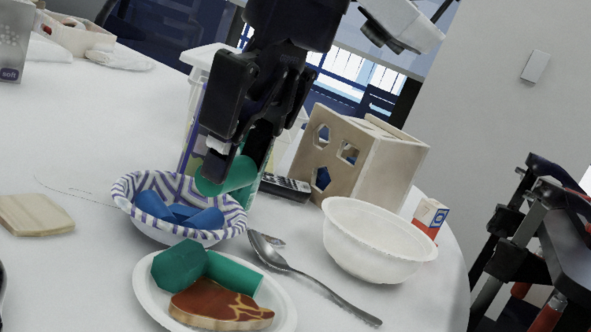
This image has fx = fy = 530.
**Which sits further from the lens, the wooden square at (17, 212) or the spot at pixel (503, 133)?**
spot at pixel (503, 133)

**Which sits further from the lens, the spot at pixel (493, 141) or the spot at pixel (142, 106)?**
spot at pixel (493, 141)

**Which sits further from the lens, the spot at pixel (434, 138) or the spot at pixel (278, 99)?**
spot at pixel (434, 138)

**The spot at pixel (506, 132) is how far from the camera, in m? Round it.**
2.1

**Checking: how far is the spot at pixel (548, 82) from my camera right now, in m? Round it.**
2.1

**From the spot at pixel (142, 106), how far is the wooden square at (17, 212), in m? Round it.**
0.5

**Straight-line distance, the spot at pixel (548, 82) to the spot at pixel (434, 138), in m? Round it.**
0.5

